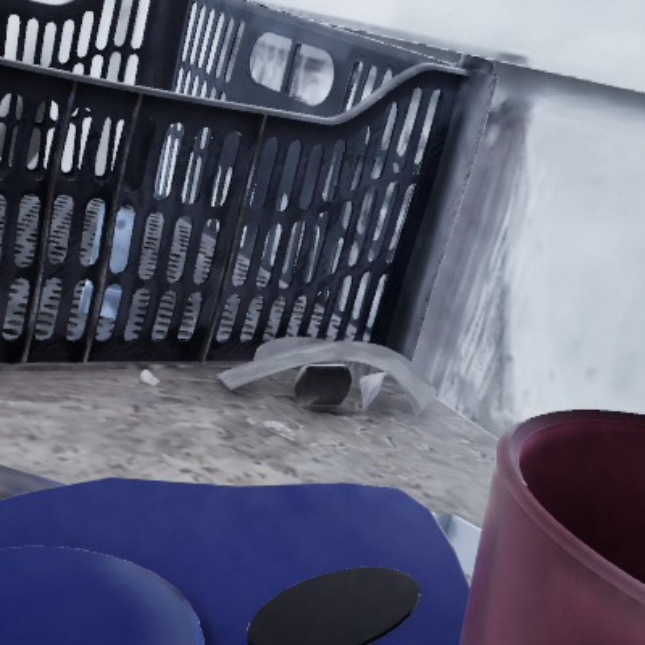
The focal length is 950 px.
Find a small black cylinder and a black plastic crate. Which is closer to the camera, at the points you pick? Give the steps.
Small black cylinder: pixel (316, 379), depth ≈ 50.0 cm
Black plastic crate: pixel (294, 149), depth ≈ 70.0 cm
Depths: 50.0 < 70.0
Closer to the camera: small black cylinder
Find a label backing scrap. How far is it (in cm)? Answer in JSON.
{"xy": [415, 386], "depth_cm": 53.5}
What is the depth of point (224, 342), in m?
0.533
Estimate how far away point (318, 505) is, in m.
0.294
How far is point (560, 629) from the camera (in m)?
0.113
